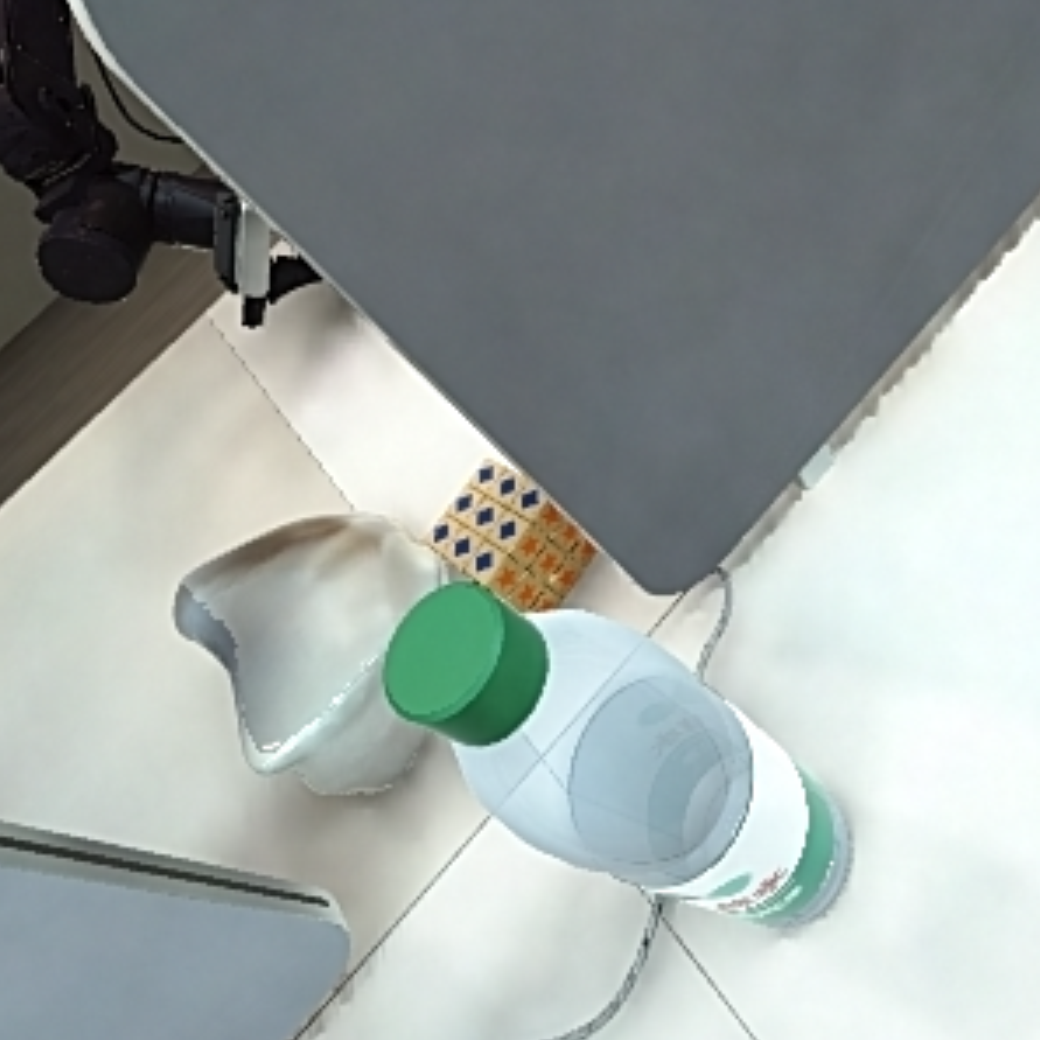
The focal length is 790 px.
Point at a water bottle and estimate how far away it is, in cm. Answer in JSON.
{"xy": [569, 702], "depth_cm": 16.5}
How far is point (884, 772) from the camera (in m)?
0.318
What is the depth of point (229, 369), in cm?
77.1
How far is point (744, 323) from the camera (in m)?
0.315
